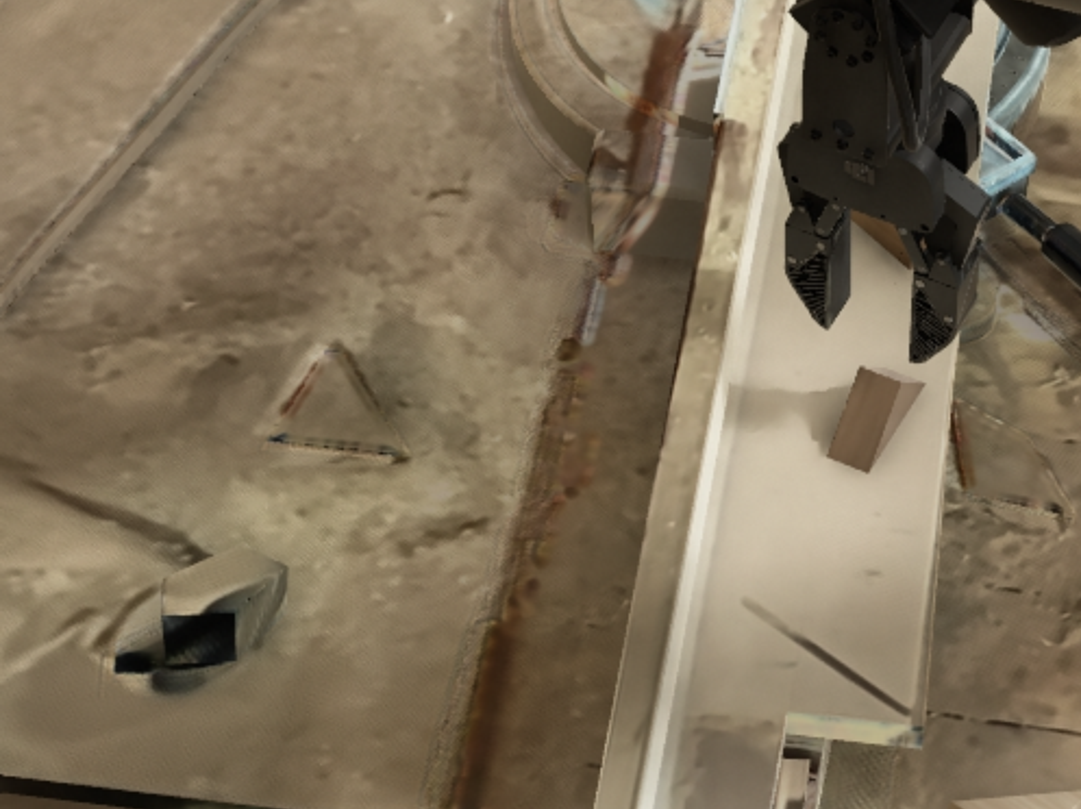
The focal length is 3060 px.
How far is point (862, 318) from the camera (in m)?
1.639
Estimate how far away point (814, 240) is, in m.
1.489
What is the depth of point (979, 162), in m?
1.722
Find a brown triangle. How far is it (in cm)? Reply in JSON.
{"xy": [855, 436], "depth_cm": 156.9}
